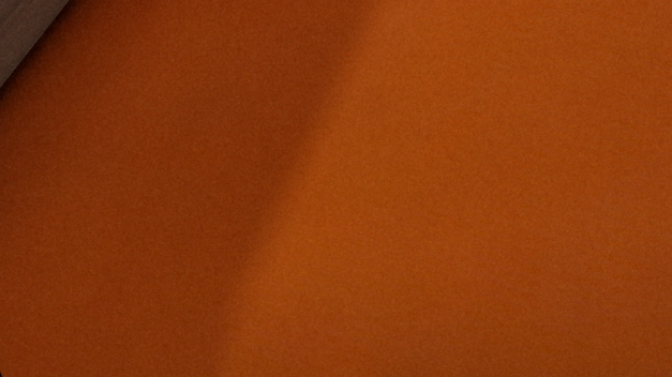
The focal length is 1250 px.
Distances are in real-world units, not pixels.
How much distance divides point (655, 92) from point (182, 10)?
6.3cm

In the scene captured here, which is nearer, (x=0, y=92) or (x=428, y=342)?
(x=428, y=342)

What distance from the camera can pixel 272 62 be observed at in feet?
0.53

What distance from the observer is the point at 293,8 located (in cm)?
16.9

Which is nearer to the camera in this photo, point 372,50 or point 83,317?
point 83,317

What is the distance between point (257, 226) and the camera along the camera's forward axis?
139 mm

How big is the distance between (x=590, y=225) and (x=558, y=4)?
0.04 metres

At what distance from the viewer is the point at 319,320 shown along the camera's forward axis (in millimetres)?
129

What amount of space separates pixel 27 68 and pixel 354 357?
6.1 cm

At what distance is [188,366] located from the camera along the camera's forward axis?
0.406ft

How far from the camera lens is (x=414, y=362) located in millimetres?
125

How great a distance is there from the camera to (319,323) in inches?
5.06

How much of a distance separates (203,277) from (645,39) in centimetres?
7.2

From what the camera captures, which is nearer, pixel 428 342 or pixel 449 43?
pixel 428 342

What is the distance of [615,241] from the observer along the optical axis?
139mm

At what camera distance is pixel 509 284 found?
0.13m

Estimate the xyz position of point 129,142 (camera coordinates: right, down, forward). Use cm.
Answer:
(-2.4, -0.5, 14.8)

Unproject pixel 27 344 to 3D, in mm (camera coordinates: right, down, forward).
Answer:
(-31, 16, 125)

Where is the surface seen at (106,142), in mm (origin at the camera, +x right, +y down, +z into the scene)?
(-27, -5, 148)

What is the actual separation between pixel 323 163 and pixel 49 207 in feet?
0.10

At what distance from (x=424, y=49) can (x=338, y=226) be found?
1.38 inches
